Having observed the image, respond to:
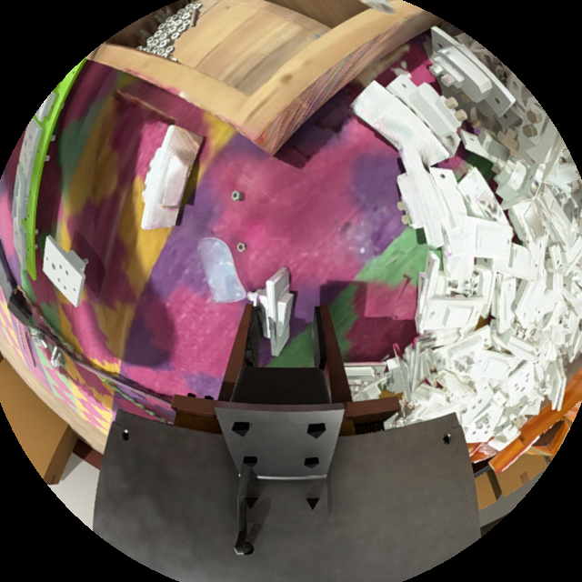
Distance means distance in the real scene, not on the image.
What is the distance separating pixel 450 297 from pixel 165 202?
0.601 ft

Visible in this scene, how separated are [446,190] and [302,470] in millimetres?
147

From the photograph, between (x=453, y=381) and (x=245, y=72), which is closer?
(x=245, y=72)

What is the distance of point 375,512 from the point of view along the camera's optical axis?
0.04m

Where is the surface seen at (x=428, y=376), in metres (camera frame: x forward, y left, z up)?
(0.165, -0.132, -0.082)

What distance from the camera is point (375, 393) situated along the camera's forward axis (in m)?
0.17

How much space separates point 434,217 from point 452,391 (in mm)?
167

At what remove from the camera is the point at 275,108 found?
53 mm

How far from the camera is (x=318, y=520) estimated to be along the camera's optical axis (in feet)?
0.12

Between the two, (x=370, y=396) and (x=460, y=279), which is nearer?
(x=460, y=279)

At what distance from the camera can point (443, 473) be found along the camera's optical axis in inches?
1.67

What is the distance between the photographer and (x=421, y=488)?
1.59 inches

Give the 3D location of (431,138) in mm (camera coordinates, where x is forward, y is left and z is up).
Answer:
(72, -71, 77)

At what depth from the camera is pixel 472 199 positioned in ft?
0.29

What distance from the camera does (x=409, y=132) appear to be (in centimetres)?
7.4

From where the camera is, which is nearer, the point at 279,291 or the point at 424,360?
the point at 279,291

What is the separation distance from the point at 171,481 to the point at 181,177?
0.13m
